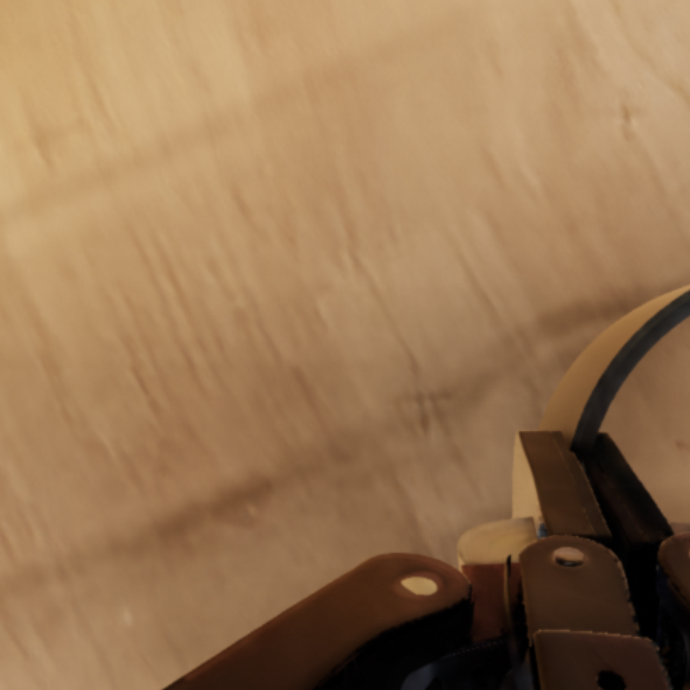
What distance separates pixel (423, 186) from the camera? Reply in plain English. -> Approximately 0.222 meters.
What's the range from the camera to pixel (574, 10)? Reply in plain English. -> It's about 0.222 meters away.
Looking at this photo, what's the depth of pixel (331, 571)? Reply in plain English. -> Depth: 0.218 meters.
